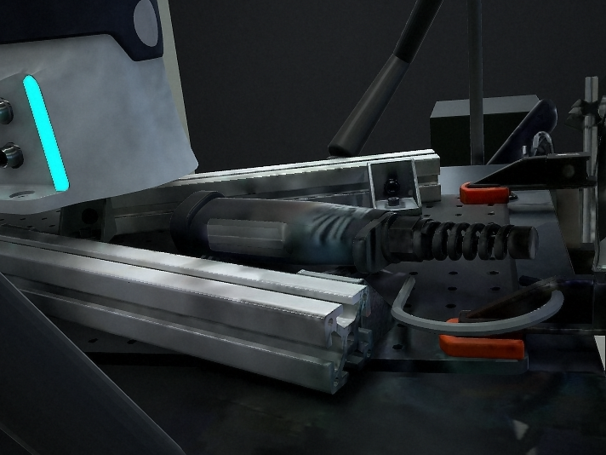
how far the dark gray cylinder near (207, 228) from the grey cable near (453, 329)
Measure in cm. 21.9
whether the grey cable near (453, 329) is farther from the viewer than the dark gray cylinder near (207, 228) No
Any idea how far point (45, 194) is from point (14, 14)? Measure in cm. 11.5
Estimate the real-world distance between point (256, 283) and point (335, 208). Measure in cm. 9.6
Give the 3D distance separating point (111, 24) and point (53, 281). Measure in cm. 17.1
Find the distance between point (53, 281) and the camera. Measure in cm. 42.1
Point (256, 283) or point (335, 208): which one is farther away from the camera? point (335, 208)
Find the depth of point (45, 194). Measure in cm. 44.4
